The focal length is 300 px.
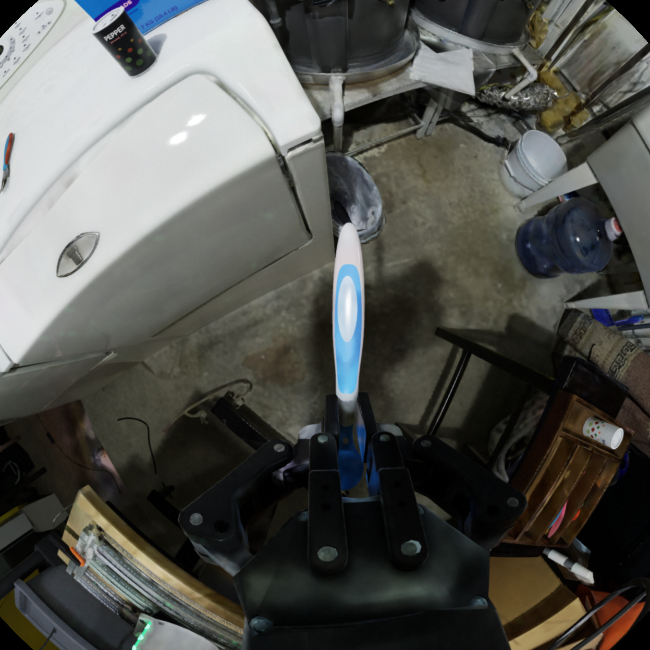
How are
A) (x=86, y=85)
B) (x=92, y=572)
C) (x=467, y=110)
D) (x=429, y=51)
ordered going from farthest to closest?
1. (x=467, y=110)
2. (x=429, y=51)
3. (x=92, y=572)
4. (x=86, y=85)

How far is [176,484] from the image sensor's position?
3.841 feet

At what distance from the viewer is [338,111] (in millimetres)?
663

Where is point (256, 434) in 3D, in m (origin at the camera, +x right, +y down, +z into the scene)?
(-0.246, 0.394, 1.007)

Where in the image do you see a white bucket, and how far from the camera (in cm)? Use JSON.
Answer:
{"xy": [543, 161], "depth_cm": 93.5}

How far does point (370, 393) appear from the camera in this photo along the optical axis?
1.12 meters

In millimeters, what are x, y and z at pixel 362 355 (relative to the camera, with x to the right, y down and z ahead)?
(142, 116, 1118)

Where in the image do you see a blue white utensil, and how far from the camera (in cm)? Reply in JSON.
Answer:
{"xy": [347, 263], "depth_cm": 15.0}

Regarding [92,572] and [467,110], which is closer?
[92,572]

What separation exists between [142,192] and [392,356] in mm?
998

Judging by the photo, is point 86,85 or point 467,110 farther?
point 467,110

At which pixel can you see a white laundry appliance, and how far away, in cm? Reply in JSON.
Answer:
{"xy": [162, 174], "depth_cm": 26.8}

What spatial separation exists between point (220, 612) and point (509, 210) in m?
1.60

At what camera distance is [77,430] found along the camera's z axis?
1196 millimetres

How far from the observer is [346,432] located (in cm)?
16.8

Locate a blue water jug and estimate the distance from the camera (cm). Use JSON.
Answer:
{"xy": [575, 227], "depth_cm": 69.5}

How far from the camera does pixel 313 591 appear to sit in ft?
0.20

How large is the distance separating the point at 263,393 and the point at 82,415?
109.6cm

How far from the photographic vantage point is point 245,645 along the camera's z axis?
44mm

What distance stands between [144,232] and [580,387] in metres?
0.76

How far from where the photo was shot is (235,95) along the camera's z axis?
0.834 ft
